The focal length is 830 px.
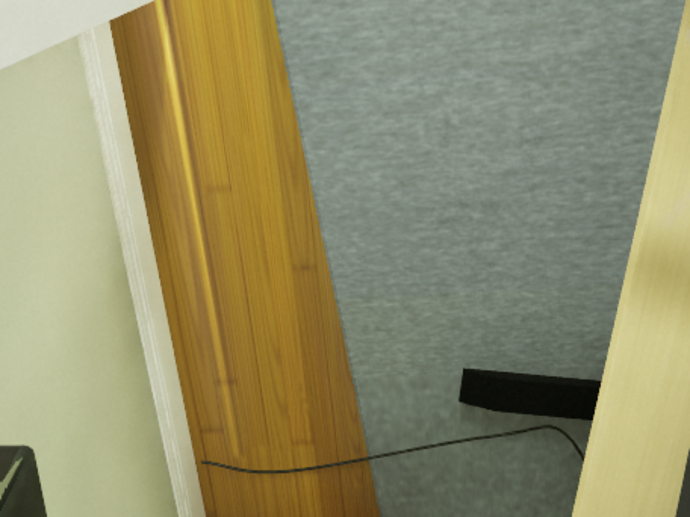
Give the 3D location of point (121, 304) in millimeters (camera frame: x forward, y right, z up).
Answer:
(1539, -415, -86)

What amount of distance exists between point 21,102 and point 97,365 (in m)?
0.47

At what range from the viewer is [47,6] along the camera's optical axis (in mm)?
988

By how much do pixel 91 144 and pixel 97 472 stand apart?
0.56 metres

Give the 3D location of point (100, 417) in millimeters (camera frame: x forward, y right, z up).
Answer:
(1411, -417, -272)

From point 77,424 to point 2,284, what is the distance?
0.32 metres

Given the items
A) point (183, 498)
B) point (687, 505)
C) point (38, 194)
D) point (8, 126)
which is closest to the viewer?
point (687, 505)

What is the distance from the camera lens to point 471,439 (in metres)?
1.82

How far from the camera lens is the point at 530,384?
1.66 m

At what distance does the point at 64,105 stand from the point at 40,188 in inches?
6.90

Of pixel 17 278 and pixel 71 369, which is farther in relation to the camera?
pixel 71 369

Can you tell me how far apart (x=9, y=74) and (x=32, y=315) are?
341 mm

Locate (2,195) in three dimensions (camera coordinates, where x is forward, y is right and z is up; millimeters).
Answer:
(1117, -464, 85)

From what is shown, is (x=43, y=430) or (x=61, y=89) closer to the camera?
(x=43, y=430)

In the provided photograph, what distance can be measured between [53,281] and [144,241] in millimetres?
393

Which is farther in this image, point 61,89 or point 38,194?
point 61,89

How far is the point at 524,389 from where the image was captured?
65.38 inches

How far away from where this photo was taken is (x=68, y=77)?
135.5 centimetres

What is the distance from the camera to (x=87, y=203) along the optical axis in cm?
140.2

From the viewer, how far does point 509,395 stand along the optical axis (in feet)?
5.47

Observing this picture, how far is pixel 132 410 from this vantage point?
156.5 cm

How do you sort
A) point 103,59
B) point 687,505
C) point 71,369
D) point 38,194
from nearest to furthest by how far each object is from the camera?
point 687,505 < point 38,194 < point 71,369 < point 103,59

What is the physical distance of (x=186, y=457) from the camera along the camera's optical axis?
1849mm
